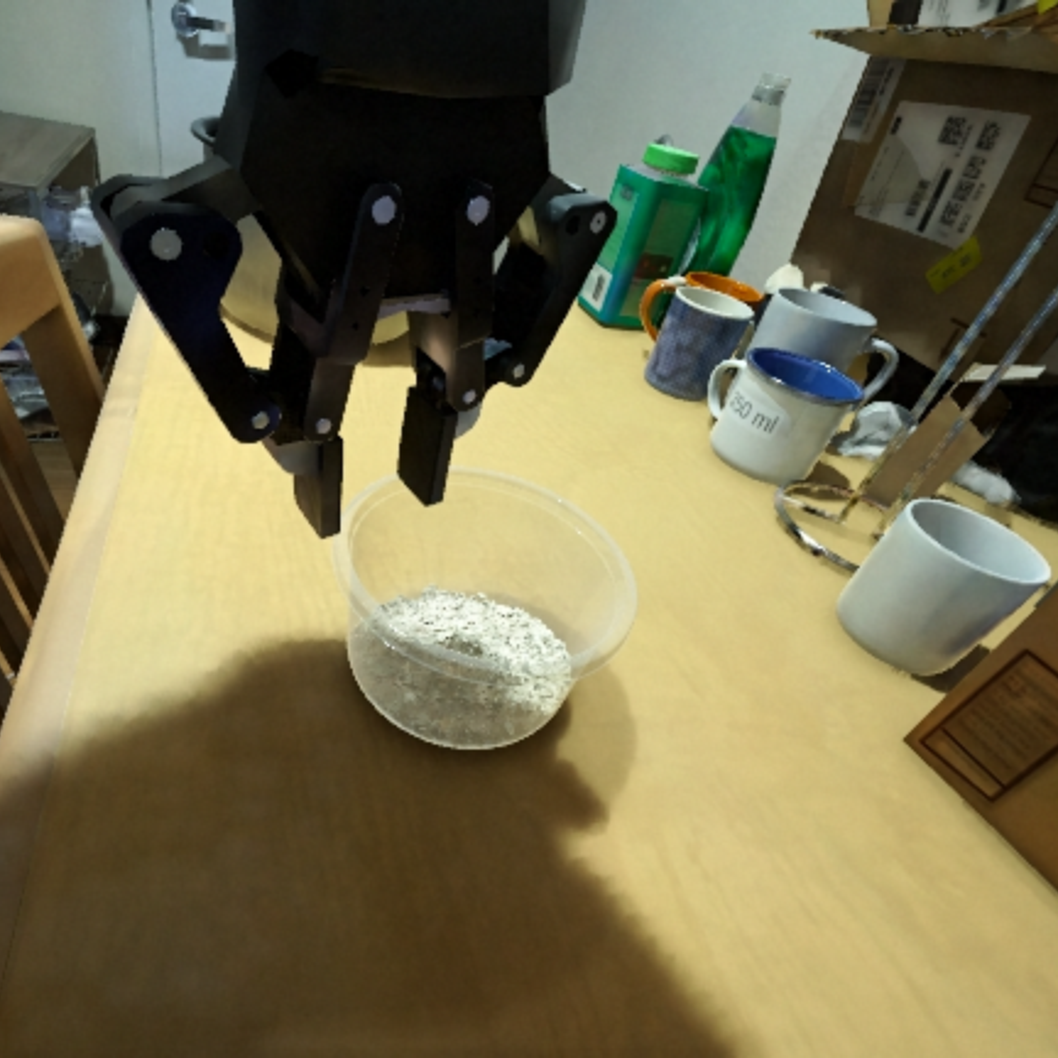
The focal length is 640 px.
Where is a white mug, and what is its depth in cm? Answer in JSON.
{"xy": [780, 405], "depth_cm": 52.5}
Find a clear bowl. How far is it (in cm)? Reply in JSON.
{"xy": [510, 532], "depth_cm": 35.5}
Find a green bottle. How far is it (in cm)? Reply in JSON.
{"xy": [721, 228], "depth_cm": 72.6}
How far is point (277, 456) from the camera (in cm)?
18.2
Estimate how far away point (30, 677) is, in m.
0.287
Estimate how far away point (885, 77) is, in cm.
65.2
